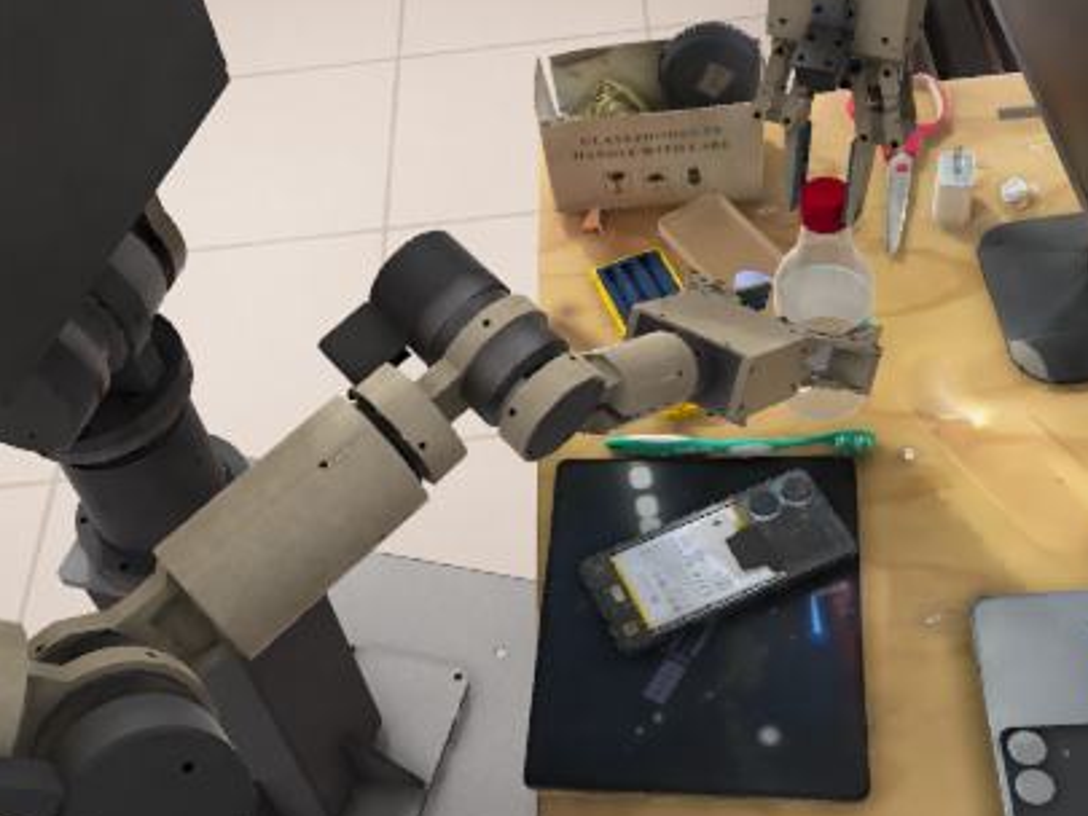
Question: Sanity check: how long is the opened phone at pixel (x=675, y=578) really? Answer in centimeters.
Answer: Approx. 17.5cm

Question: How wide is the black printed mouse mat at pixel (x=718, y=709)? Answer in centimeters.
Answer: Approx. 21.3cm

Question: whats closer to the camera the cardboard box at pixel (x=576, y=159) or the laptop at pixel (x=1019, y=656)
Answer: The laptop

